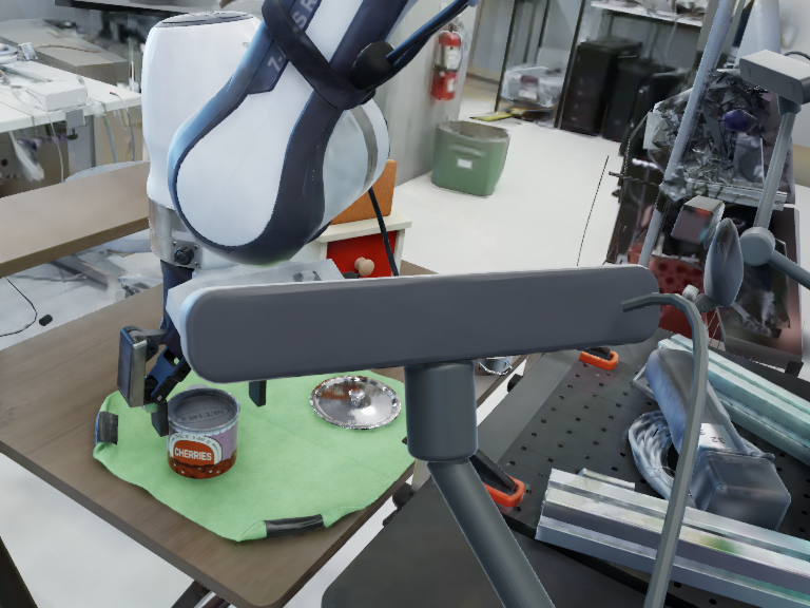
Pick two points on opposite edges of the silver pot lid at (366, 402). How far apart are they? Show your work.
Actual size ≈ 9.8 cm
Edge pixels: (310, 402), (400, 402)
Apparent size = 400 − 310 = 90 px
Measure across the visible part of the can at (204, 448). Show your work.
Actual size ≈ 6.2 cm
Edge pixels: (166, 451), (237, 447)
Apparent size = √((237 − 166)² + (451 − 447)²) = 71 px
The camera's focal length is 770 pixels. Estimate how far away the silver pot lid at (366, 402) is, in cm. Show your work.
Depth = focal length × actual size / apparent size = 770 × 9.8 / 90 = 83.8 cm
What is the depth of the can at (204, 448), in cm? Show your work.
Depth = focal length × actual size / apparent size = 770 × 6.2 / 71 = 67.2 cm
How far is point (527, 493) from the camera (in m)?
0.621
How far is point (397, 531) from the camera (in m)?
0.579
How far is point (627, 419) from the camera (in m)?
0.734
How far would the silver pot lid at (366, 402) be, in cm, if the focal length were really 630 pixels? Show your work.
Depth = focal length × actual size / apparent size = 630 × 9.8 / 90 = 68.6 cm
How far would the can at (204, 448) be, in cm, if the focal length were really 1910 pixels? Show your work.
Depth = focal length × actual size / apparent size = 1910 × 6.2 / 71 = 166.8 cm
